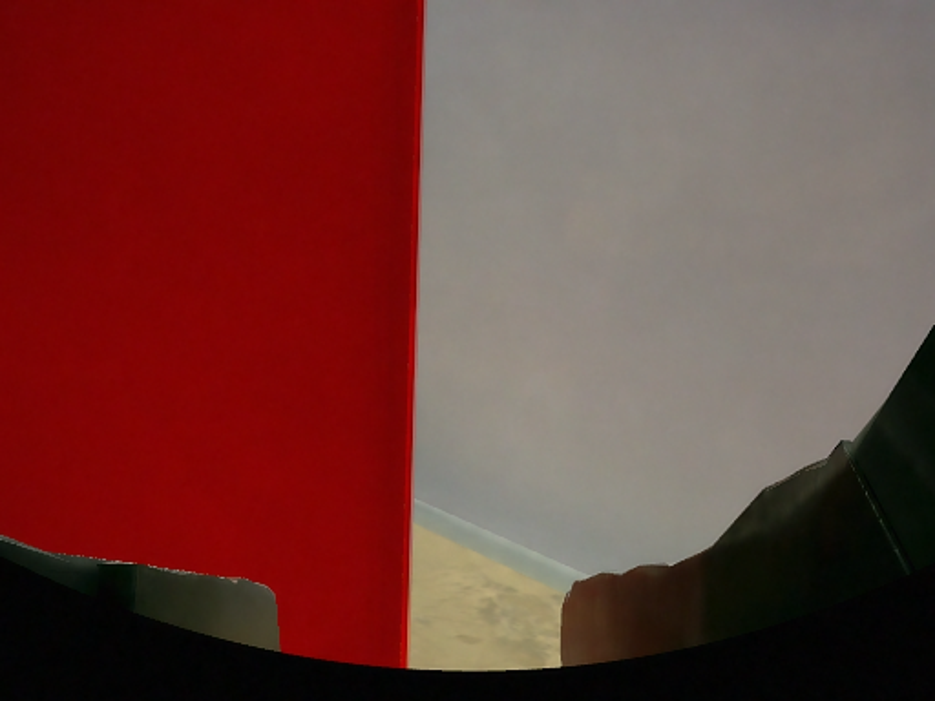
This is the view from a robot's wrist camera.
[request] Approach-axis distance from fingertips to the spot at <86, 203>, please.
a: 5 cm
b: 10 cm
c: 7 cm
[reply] b
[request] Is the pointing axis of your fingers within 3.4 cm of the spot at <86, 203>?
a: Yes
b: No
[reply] b
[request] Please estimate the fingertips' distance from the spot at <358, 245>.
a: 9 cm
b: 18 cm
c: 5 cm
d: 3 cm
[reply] a
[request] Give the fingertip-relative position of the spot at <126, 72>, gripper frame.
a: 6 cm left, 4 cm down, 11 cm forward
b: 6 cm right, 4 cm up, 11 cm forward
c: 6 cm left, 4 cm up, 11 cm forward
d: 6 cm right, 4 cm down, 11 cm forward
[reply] c
